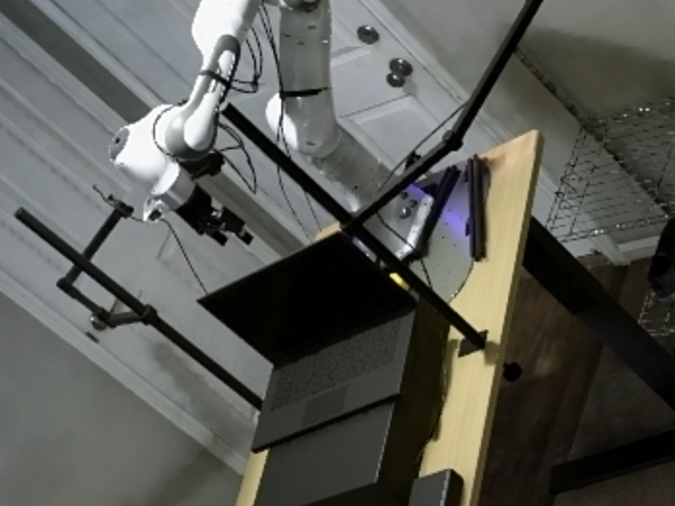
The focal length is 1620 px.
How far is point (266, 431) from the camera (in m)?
3.335
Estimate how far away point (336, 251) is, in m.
3.150
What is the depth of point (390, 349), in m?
3.184
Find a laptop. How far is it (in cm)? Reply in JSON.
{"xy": [313, 338], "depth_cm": 337.7}
